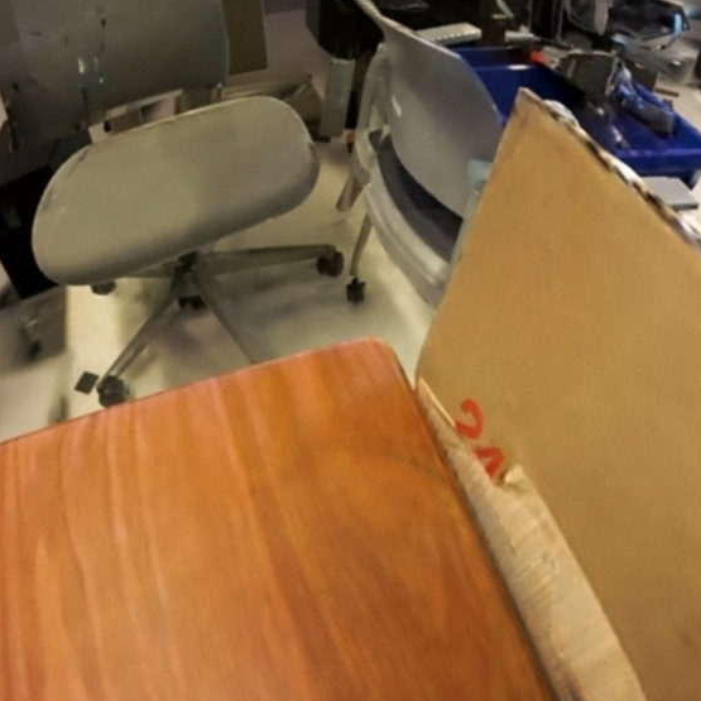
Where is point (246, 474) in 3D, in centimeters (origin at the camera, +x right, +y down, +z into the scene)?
(-5.3, 6.3, 28.8)

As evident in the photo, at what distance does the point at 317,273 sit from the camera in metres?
1.52

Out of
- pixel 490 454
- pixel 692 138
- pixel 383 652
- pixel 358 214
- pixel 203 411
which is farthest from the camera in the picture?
pixel 358 214

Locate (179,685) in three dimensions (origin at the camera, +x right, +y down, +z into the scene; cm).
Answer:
(-7.7, 14.5, 21.8)

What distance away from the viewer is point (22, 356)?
1.38 metres

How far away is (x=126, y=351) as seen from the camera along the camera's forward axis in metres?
1.24

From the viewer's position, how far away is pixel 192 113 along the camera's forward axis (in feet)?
3.73

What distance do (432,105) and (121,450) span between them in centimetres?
59.5

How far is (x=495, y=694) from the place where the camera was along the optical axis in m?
0.21

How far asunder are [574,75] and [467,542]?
968 millimetres

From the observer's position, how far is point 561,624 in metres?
0.24

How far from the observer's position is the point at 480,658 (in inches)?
8.83

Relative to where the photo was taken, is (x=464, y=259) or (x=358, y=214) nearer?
(x=464, y=259)

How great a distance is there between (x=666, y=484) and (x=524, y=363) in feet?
0.29

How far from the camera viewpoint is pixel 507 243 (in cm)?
25.4

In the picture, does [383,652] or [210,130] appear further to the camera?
[210,130]

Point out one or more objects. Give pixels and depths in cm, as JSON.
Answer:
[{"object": "chair", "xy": [445, 190], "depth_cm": 76.5}]

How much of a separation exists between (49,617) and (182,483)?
99 mm
